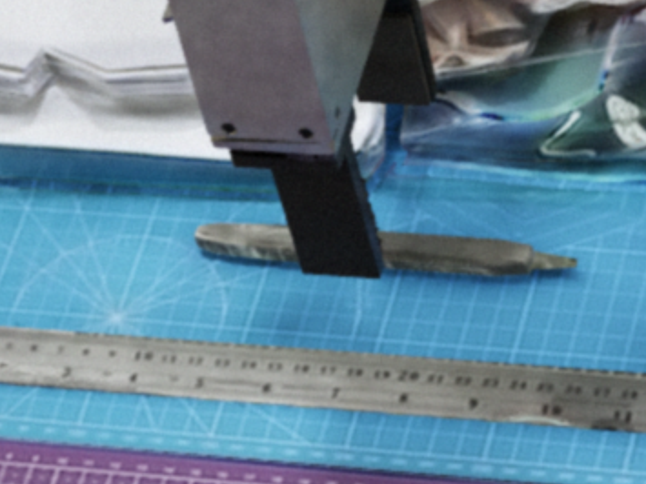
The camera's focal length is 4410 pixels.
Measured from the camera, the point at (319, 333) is 5.2 ft away.
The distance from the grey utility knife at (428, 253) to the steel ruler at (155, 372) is 0.4 ft.
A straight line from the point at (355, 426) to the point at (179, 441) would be 0.2 ft long.
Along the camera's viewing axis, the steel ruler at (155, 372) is 5.2 ft out.
